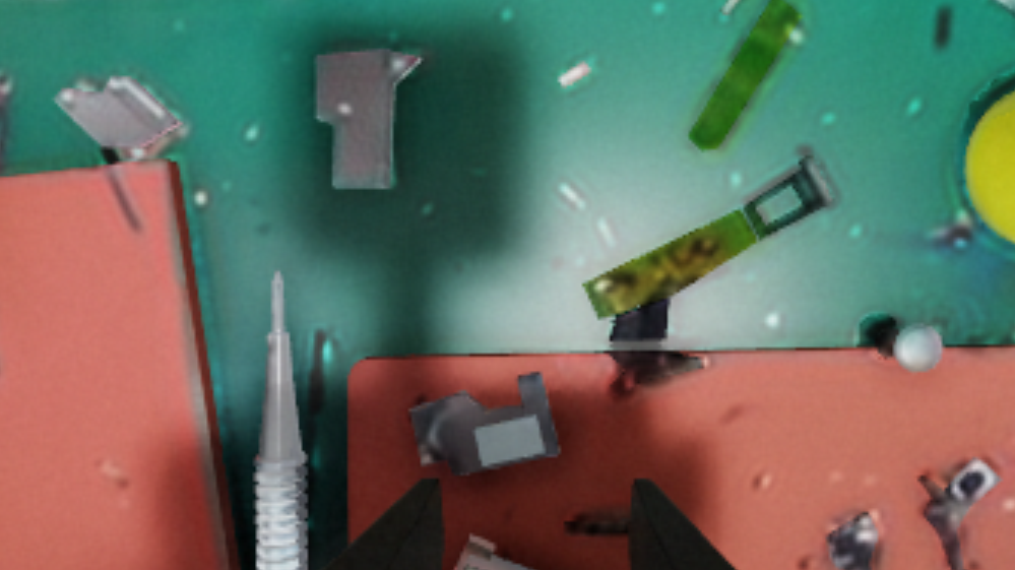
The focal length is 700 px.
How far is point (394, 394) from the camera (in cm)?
15.8
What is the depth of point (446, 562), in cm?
16.0
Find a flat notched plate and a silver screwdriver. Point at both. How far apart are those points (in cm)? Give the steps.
Flat notched plate: pixel (361, 89), depth: about 15.8 cm
Silver screwdriver: pixel (272, 544), depth: about 15.4 cm
Gap across the image: about 10.4 cm
Depth gap = 15.8 - 15.4 = 0.4 cm
Straight-line distance = sqrt(gap across the image^2 + depth gap^2) = sqrt(10.4^2 + 0.4^2) = 10.4 cm
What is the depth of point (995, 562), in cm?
16.1
